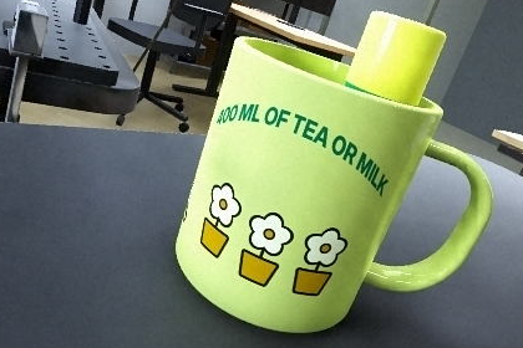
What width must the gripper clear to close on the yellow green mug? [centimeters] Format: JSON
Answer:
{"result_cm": 11.6}
